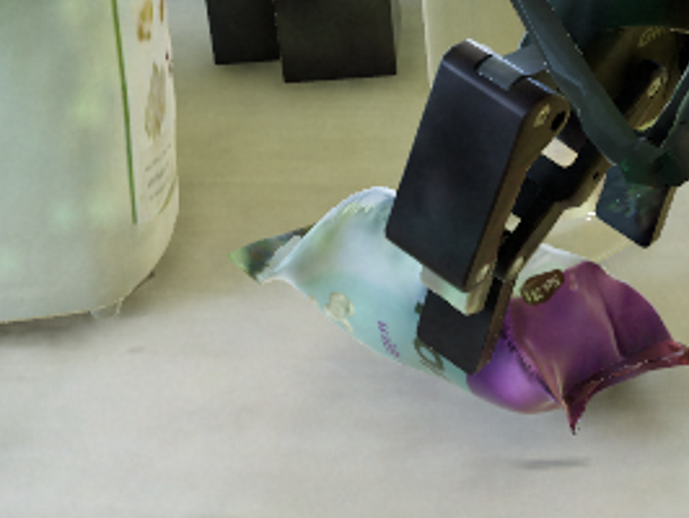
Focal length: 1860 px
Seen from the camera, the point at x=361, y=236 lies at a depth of 56.5 centimetres.
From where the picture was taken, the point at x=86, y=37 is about 61.2 centimetres away.
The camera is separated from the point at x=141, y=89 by 65.3 centimetres.
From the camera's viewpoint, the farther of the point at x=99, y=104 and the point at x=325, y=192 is the point at x=325, y=192.
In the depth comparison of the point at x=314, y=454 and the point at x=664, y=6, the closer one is the point at x=664, y=6.
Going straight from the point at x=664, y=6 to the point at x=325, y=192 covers 32.1 centimetres.
